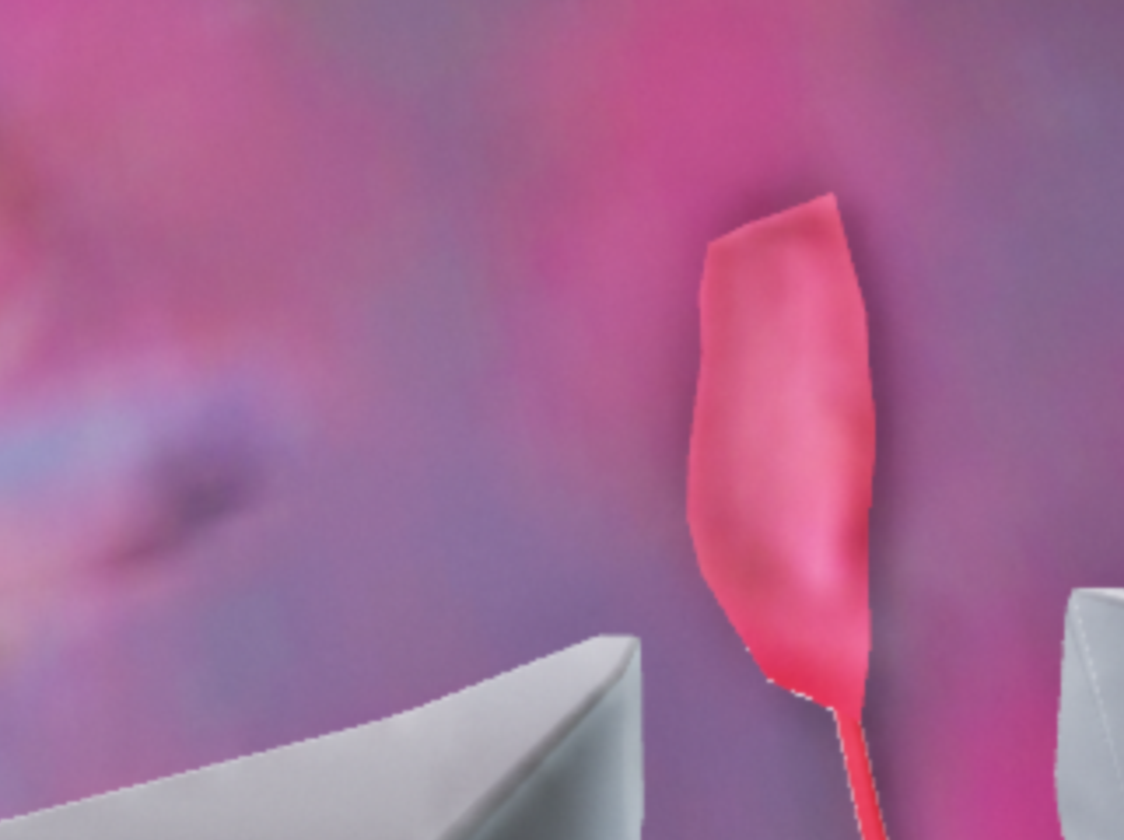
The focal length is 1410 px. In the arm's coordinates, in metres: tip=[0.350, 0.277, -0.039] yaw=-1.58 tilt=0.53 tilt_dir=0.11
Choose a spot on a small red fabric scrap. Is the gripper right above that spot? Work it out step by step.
Small red fabric scrap: at (779, 502)
Spot straight below the gripper: (838, 716)
Error right in the picture: about -0.004 m
Error up in the picture: about 0.018 m
Picture right, in the arm's axes = (cos(yaw), sin(yaw)) = (cos(-1.58), sin(-1.58)) = (-0.009, -1.000)
Picture up, in the arm's axes = (-sin(yaw), cos(yaw)) = (1.000, -0.009)
Move = error right * picture right + error up * picture up = -0.004 * (-0.009, -1.000) + 0.018 * (1.000, -0.009) = (0.018, 0.004) m
Target = tip + move = (0.350, 0.277) + (0.018, 0.004) = (0.368, 0.281) m
Distance to move = sqrt(0.018^2 + 0.004^2) = 0.018 m
Lined up (within 0.02 m)? 0.018 < 0.02, so yes
